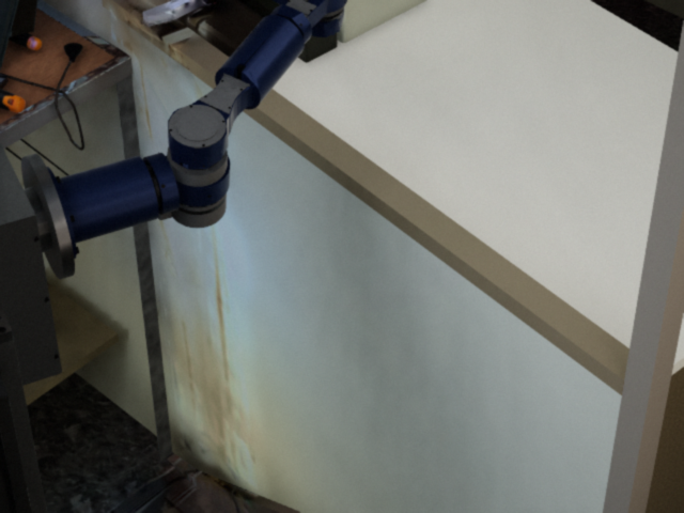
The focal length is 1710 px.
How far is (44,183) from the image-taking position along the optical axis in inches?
79.13

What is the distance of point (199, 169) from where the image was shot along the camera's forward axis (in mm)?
2083

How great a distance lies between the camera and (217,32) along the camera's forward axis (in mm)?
2653

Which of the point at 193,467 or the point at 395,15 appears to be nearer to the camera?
the point at 395,15

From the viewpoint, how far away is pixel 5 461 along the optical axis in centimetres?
190.9

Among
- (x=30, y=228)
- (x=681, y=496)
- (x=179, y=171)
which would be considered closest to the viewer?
(x=30, y=228)

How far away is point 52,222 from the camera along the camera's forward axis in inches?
78.98

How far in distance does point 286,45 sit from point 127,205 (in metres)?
0.294

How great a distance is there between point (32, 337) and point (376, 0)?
0.912 m

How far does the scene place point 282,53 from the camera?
2151mm

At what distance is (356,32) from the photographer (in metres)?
2.704

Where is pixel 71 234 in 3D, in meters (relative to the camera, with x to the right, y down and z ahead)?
(-0.323, -0.026, 2.034)

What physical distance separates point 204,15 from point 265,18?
1.717 feet

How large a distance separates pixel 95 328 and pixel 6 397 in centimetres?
147.0

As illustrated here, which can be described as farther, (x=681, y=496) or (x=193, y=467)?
(x=193, y=467)

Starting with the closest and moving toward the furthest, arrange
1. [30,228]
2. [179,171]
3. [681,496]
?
[30,228], [179,171], [681,496]

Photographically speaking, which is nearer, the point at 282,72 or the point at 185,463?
the point at 282,72

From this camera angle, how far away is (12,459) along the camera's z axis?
1.893m

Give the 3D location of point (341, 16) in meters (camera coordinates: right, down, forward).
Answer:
(-0.001, -0.322, 2.289)

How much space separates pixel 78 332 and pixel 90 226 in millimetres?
1254

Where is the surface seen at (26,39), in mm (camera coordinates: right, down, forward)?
(-511, -352, 2763)

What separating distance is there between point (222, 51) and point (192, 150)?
629 millimetres

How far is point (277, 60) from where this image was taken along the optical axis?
214.4 centimetres
